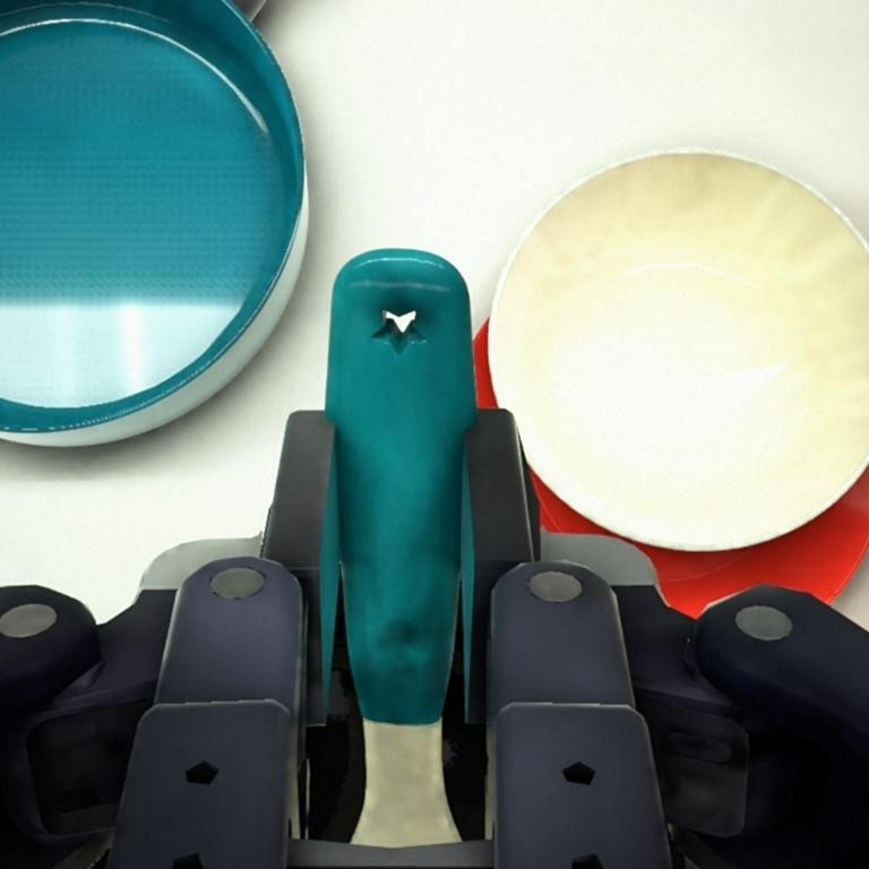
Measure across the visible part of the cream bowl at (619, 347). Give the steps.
Actual size ≈ 8.3 cm
Edge pixels: (602, 167), (790, 530)
Size in pixels = √((790 − 602)² + (530 − 167)²) = 409 px
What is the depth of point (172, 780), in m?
0.093
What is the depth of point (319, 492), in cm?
14.2
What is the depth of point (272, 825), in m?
0.089
